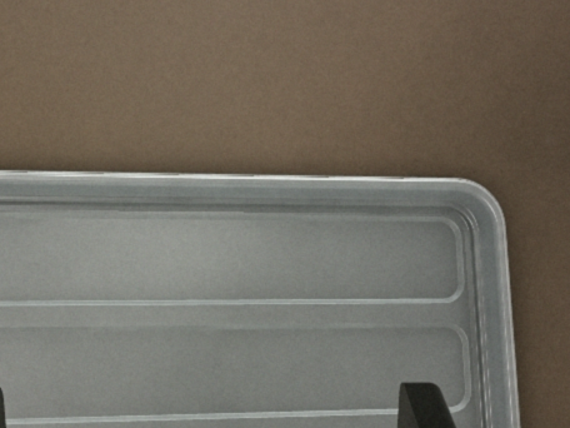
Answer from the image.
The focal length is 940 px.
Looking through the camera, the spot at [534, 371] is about 37.7 cm away.
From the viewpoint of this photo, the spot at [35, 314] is 33.8 cm away.
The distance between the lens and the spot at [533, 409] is 37.5 cm.
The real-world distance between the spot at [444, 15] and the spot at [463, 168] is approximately 6.5 cm.
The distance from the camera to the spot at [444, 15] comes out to 39.7 cm.
